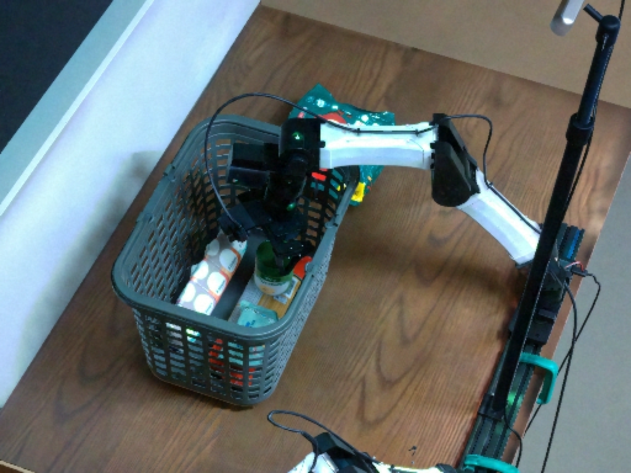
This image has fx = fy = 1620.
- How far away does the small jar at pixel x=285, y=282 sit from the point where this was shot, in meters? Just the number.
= 2.76
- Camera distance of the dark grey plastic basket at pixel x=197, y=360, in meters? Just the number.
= 2.60
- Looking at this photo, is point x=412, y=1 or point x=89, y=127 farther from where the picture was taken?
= point x=412, y=1
